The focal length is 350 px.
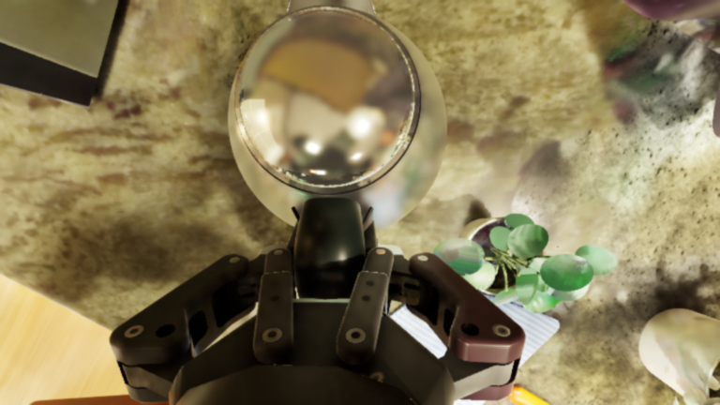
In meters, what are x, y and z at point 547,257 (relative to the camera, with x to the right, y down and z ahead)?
(0.167, 0.049, 0.310)

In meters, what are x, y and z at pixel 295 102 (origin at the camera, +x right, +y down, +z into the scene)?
(-0.024, -0.037, 0.130)

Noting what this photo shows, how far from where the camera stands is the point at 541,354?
1.402 ft

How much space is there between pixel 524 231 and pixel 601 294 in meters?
0.25

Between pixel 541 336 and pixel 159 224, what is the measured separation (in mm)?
475

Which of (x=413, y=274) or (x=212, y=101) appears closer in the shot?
(x=413, y=274)

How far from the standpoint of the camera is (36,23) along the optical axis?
1.003 ft

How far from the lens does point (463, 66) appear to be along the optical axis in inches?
15.82

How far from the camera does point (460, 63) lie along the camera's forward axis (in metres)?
0.40

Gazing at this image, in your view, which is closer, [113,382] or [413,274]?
[413,274]

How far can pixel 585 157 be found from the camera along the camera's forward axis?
0.41 metres

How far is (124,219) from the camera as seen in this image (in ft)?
1.36

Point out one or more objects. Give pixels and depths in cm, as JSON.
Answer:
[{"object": "silver kettle", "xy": [334, 106], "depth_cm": 12.9}, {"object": "small green potted plant", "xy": [511, 243], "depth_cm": 26.9}]

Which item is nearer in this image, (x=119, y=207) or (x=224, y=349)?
(x=224, y=349)

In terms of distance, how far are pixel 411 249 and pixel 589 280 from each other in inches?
7.50

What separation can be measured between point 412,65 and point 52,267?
0.50 metres

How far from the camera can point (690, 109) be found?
405 mm

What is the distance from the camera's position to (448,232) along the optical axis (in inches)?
16.39
